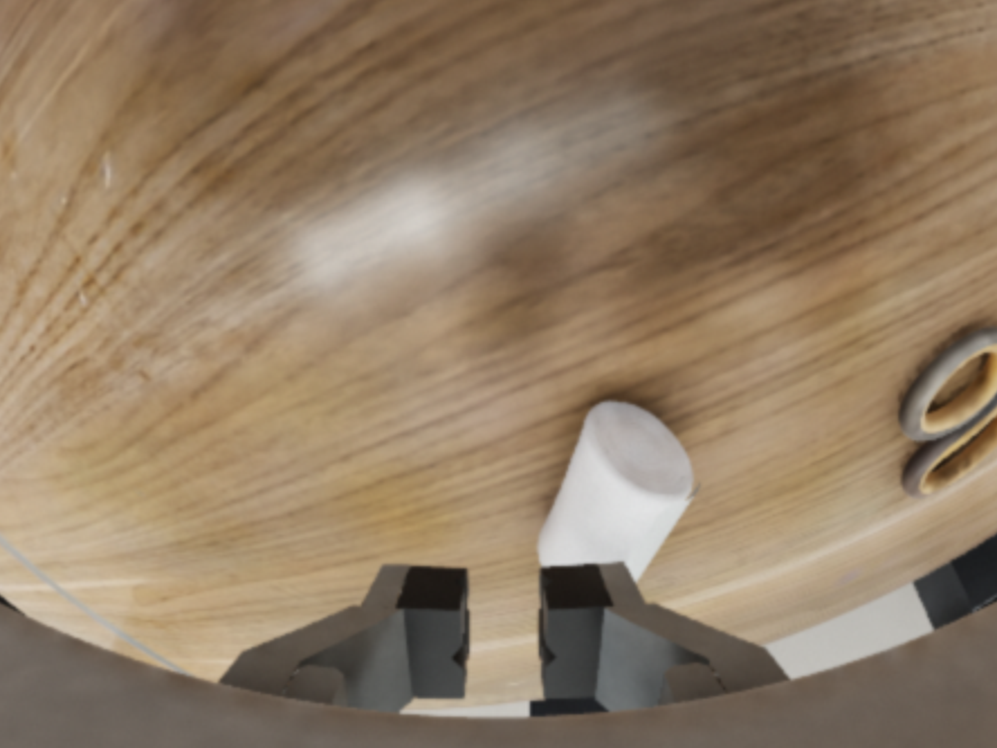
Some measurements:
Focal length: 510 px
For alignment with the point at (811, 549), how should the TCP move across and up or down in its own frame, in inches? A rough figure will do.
Right: 5 inches, then down: 2 inches.
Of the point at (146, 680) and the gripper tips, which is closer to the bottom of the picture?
The point at (146, 680).
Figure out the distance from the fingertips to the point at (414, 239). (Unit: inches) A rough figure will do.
3 inches.
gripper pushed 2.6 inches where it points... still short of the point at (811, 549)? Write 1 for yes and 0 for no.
1
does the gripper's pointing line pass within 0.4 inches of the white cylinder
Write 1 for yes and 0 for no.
0
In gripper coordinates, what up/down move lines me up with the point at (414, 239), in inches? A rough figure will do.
Up: 3 inches.
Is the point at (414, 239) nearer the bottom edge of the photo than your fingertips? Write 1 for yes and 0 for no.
0.
